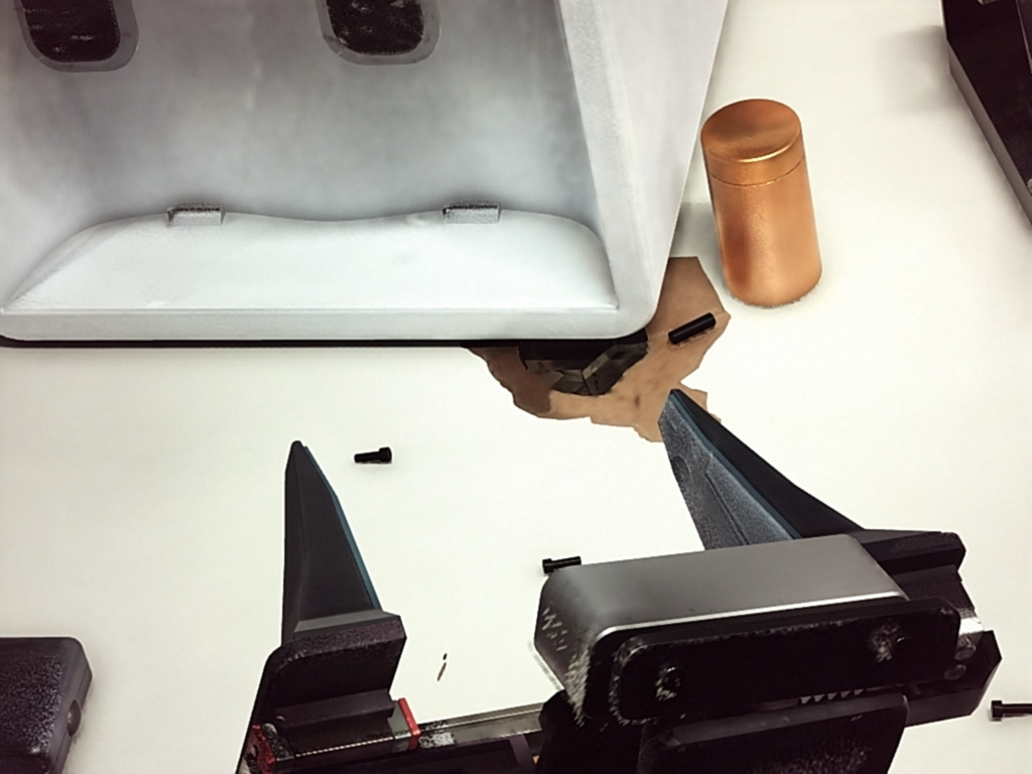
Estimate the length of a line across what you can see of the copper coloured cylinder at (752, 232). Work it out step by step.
Actual size ≈ 3.3 cm
Endpoints: (717, 238), (816, 223)
Size in the image = sqrt((816 - 717)^2 + (238 - 223)^2) = 100 px
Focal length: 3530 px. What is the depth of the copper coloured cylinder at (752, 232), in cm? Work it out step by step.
Depth = focal length * actual size / size in the image = 3530 * 3.3 / 100 = 116.5 cm
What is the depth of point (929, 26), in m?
1.287
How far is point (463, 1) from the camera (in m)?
1.158
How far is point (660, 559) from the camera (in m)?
0.663
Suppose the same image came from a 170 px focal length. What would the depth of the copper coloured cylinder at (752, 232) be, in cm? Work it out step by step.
Depth = focal length * actual size / size in the image = 170 * 3.3 / 100 = 5.6 cm
